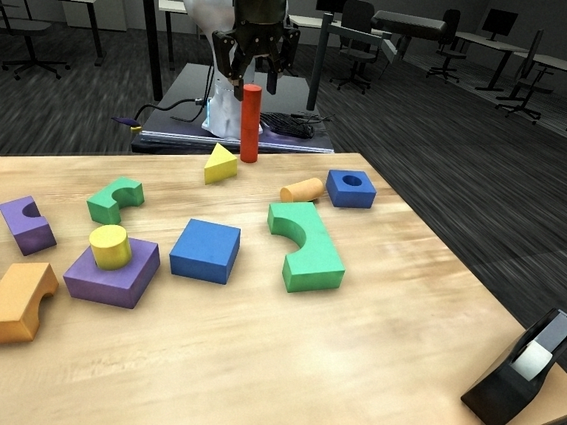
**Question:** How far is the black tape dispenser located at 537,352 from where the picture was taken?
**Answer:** I'd estimate 32.7cm.

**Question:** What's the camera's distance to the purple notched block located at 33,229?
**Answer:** About 39.9cm from the camera.

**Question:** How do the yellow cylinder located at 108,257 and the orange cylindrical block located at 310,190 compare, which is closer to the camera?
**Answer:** The yellow cylinder sits closer.

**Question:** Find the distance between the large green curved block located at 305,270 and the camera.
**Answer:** About 40.8cm.

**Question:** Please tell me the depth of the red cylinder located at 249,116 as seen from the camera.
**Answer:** I'd say 61.4cm.

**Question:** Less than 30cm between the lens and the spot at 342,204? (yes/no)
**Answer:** no

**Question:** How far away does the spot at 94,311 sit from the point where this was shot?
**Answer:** It's roughly 36.3cm from the lens.

